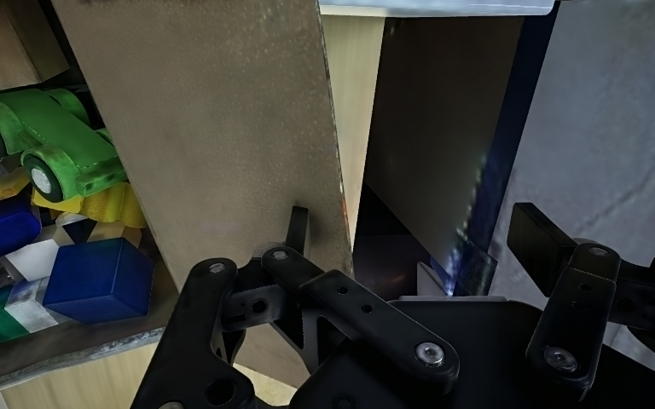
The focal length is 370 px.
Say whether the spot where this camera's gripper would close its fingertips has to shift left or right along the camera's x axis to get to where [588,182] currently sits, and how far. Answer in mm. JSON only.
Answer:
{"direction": "right", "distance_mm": 258}

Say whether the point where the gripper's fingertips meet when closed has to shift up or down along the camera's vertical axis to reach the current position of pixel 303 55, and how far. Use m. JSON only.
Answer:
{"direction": "up", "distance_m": 0.051}

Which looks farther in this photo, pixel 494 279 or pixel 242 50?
pixel 494 279

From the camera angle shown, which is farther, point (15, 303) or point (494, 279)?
point (494, 279)

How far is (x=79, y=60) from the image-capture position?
172mm

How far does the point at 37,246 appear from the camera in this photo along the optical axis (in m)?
0.265

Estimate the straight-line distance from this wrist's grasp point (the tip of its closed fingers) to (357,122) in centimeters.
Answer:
19.5

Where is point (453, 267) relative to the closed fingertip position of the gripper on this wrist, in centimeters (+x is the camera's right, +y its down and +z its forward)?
(19.7, 11.5, 50.7)

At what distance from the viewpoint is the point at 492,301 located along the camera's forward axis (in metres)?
0.097

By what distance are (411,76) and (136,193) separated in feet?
2.262

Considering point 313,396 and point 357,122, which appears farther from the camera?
point 357,122

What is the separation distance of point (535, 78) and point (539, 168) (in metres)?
0.115

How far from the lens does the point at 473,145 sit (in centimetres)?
59.6

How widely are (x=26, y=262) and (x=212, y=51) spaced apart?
0.246 meters

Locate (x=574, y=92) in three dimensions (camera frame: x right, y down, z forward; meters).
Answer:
(0.285, -0.129, 0.422)

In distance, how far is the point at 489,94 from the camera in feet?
1.808

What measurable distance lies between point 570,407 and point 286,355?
0.609 ft

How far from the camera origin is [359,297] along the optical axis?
0.089 meters

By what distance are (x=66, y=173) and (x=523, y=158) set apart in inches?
19.95

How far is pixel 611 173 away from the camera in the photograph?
1.274 ft

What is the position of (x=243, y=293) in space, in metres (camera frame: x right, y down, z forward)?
(-0.025, 0.027, 0.111)

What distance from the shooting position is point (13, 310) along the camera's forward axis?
0.263 metres

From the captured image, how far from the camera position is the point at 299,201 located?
15.2cm

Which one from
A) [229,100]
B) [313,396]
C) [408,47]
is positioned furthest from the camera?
[408,47]

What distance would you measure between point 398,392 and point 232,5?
12.1 cm

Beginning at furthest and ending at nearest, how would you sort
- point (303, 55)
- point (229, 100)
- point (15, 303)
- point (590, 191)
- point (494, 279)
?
point (494, 279)
point (590, 191)
point (15, 303)
point (229, 100)
point (303, 55)

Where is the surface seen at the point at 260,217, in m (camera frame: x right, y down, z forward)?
(-0.031, 0.006, 0.170)
